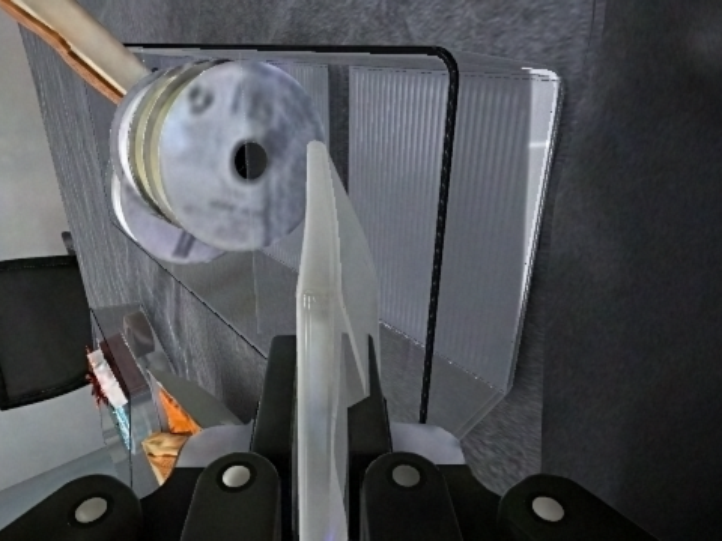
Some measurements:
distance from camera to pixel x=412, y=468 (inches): 3.0
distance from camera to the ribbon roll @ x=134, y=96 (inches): 9.6
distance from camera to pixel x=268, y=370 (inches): 4.0
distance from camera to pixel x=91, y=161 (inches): 25.0
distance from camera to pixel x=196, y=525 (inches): 2.6
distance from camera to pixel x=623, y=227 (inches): 7.5
